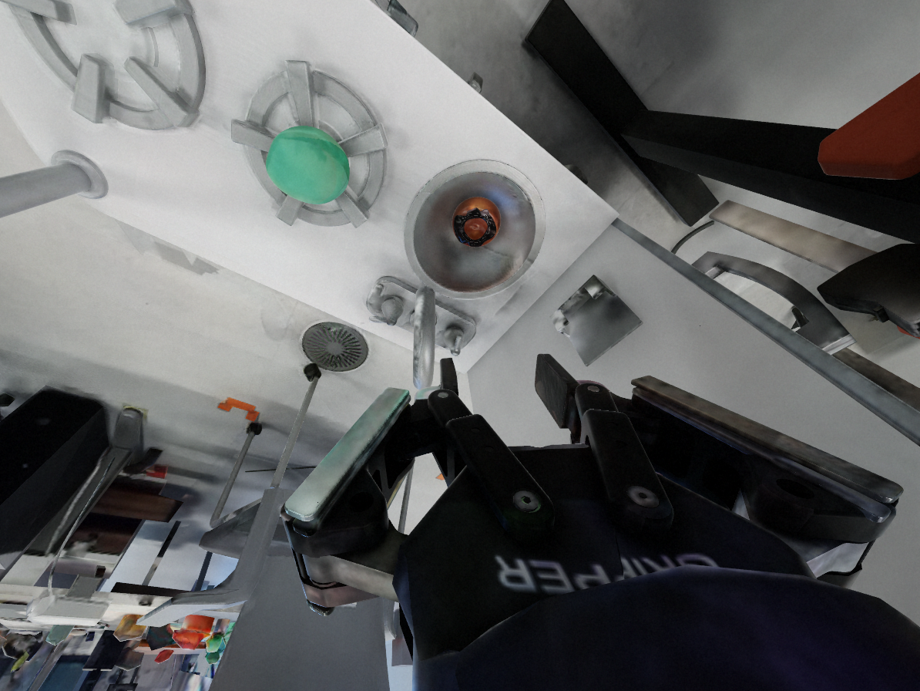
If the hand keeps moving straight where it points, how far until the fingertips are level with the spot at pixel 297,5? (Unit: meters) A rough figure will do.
about 0.16 meters
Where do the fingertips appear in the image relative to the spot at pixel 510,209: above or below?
below
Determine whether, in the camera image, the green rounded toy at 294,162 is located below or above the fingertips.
above
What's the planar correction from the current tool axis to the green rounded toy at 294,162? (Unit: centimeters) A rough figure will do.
14 centimeters to the left and 12 centimeters up
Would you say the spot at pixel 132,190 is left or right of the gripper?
left
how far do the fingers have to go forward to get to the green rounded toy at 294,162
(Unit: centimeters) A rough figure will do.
about 13 centimeters
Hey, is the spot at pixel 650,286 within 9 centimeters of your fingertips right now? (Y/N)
N
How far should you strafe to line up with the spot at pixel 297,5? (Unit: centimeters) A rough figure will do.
14 centimeters to the left
